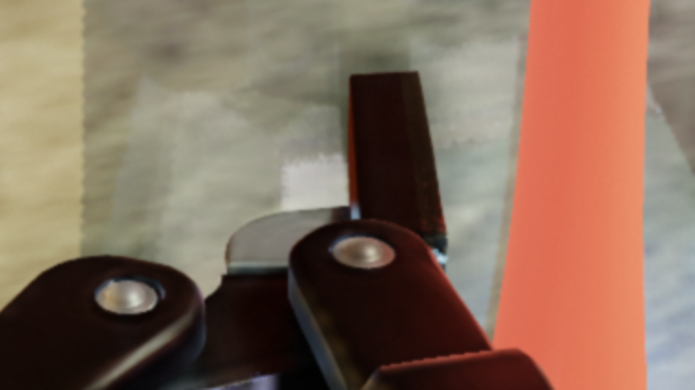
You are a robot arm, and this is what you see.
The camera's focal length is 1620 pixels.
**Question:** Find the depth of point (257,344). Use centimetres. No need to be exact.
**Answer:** Roughly 13 cm.

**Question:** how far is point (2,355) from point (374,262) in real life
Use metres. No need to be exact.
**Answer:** Roughly 0.03 m.

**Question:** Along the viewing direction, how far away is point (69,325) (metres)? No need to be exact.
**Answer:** Roughly 0.12 m.

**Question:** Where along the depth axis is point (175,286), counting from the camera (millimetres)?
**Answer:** Roughly 123 mm.

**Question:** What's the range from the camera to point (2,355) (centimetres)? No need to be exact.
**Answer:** Roughly 11 cm.

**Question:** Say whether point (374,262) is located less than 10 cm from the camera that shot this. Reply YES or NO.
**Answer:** NO.

